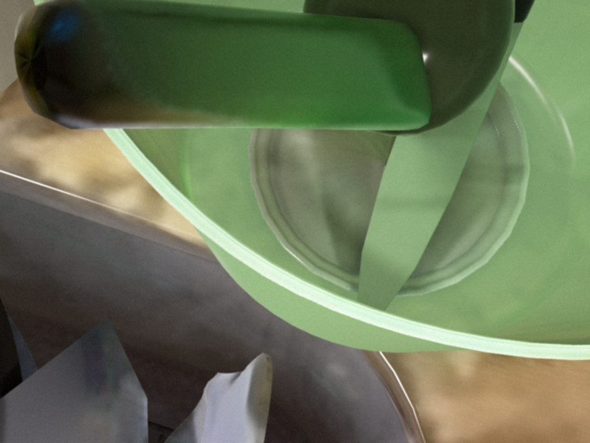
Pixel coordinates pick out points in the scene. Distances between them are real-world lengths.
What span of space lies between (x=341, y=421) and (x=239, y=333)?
4.6cm

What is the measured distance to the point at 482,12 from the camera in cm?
22.9

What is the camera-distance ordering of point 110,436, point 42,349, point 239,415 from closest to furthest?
point 239,415, point 110,436, point 42,349

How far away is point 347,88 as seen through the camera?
0.626 ft

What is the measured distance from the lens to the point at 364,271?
1.079 feet

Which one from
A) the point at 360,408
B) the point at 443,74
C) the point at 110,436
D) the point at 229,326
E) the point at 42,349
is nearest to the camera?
the point at 443,74

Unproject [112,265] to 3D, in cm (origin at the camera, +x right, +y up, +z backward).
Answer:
(-5.5, -1.3, -42.2)

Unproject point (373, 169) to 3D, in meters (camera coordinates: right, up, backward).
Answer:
(0.020, 0.013, -0.353)

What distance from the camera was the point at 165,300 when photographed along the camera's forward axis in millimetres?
449

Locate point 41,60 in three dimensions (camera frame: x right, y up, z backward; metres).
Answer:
(-0.022, 0.014, -0.123)

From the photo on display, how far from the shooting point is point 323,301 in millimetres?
237

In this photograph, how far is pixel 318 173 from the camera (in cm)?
35.1

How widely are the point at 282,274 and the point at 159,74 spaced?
102mm

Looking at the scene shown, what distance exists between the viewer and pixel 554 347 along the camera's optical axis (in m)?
0.234

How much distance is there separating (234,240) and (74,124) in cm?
10.9

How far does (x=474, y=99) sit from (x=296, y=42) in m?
0.068

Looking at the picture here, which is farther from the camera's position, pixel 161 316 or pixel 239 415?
pixel 161 316

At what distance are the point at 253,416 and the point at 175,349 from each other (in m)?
0.211

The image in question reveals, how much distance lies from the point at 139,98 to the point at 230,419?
223mm

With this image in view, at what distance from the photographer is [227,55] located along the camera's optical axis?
154 millimetres

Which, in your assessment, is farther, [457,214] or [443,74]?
[457,214]

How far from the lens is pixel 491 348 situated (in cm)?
23.5

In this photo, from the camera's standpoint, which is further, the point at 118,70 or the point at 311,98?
the point at 311,98
